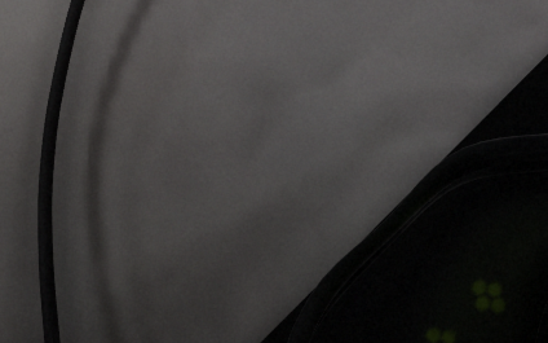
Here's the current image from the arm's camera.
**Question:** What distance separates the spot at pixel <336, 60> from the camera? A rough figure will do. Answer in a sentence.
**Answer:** The z-distance from the camera to the spot at pixel <336, 60> is 19 cm.

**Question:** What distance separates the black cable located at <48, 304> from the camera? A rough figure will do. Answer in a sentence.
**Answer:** The z-distance from the camera to the black cable located at <48, 304> is 15 cm.

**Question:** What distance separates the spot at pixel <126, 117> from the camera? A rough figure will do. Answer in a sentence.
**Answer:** The z-distance from the camera to the spot at pixel <126, 117> is 19 cm.

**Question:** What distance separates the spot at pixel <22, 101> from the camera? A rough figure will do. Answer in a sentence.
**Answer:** The z-distance from the camera to the spot at pixel <22, 101> is 19 cm.

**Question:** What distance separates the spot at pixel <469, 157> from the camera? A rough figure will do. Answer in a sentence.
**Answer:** The z-distance from the camera to the spot at pixel <469, 157> is 13 cm.

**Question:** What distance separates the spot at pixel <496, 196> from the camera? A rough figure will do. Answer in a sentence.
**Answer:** The z-distance from the camera to the spot at pixel <496, 196> is 17 cm.

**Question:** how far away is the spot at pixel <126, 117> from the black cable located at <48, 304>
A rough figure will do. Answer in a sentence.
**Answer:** The distance from the black cable located at <48, 304> to the spot at pixel <126, 117> is 7 cm.

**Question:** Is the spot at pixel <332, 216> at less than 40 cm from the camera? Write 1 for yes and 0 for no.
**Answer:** 1

